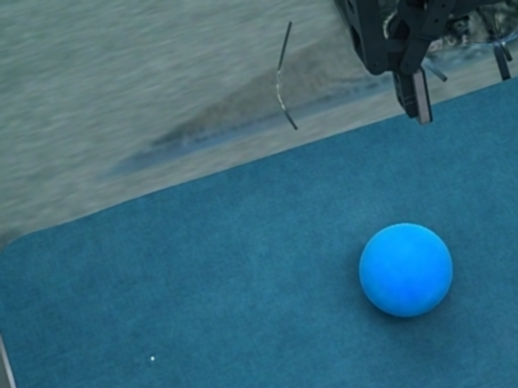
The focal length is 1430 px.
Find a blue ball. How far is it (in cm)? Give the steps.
Pixel: (418, 275)
Edges: (405, 223), (405, 316)
Apparent size = 316 − 223 = 93 px
Physical size ≈ 6.3 cm
Depth = focal length × physical size / apparent size = 1430 × 6.3 / 93 = 96.9 cm
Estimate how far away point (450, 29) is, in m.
2.029
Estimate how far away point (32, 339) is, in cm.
99.4
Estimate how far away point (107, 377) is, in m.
0.977
